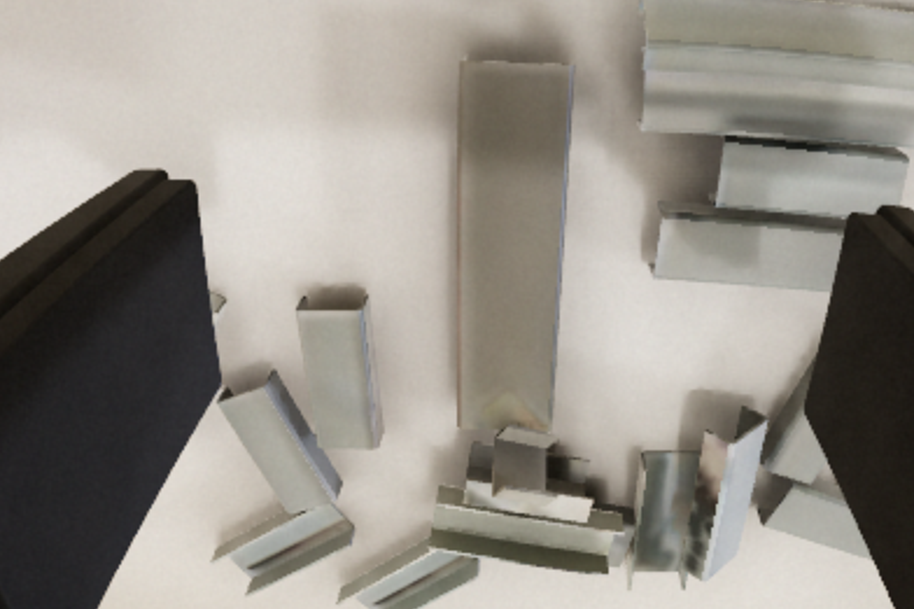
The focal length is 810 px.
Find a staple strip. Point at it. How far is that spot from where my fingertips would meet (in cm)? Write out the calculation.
Where the fingertips would meet: at (517, 298), depth ~ 7.6 cm
Staple strip: at (493, 187), depth ~ 9.5 cm
Forward = object depth - fingertip depth = 9.5 - 7.6 = 1.9 cm
Right of the fingertips ~ -0.3 cm
Down from the fingertips ~ -1.4 cm
Distance = sqrt(forward**2 + right**2 + down**2) = sqrt(1.9**2 + (-0.3)**2 + (-1.4)**2) = 2.4 cm
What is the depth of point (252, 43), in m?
0.092
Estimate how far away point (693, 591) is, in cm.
13.6
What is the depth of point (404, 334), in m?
0.112
